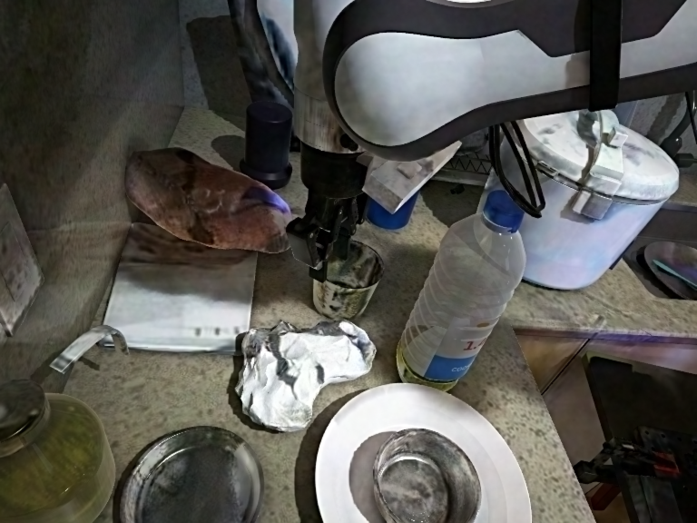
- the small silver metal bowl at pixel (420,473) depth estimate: 51 cm
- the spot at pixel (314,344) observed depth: 56 cm
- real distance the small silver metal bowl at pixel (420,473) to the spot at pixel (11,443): 39 cm
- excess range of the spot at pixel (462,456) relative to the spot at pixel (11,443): 17 cm
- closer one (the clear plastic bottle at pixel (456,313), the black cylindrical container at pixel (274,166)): the clear plastic bottle
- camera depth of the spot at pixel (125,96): 65 cm
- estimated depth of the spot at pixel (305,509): 47 cm
